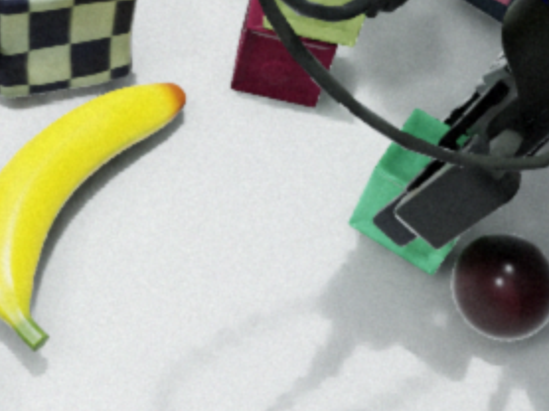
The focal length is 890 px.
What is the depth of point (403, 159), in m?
0.47
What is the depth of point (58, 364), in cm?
41.3
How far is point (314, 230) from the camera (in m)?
0.49
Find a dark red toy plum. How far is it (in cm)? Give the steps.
Location: (524, 291)
Endpoints: (505, 233), (505, 339)
Apparent size = 339 - 233 = 106 px
Actual size ≈ 5.2 cm
Distance from the camera = focal length · actual size / apparent size = 890 · 5.2 / 106 = 43.7 cm
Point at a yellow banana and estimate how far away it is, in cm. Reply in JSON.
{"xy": [2, 228], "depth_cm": 41.7}
